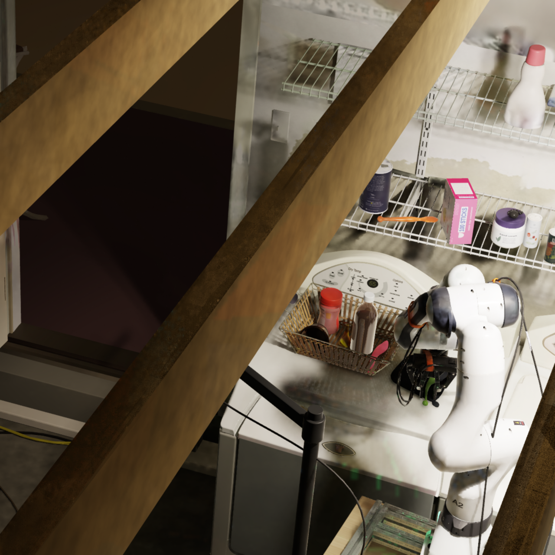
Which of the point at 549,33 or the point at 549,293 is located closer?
the point at 549,33

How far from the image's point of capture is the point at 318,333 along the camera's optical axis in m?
4.422

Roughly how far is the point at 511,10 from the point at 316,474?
138.4 cm

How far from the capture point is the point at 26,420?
544.8cm

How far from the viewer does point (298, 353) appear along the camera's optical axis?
14.418ft

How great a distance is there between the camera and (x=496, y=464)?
11.959 feet

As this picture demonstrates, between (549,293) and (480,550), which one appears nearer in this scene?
(480,550)

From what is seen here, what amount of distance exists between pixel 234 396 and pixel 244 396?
2.8 centimetres

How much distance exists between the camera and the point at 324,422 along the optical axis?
349.2 cm

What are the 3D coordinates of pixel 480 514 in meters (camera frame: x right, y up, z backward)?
(0.484, -0.567, -3.724)

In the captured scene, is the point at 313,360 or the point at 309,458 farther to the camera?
the point at 313,360

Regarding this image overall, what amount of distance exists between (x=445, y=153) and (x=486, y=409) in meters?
1.220

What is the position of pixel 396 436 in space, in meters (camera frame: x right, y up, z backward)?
(0.319, -0.425, -4.170)

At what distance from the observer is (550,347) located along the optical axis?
442.2 centimetres

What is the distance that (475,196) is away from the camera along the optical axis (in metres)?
4.303

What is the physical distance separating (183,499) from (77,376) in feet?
1.965

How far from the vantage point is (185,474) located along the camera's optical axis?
5316mm
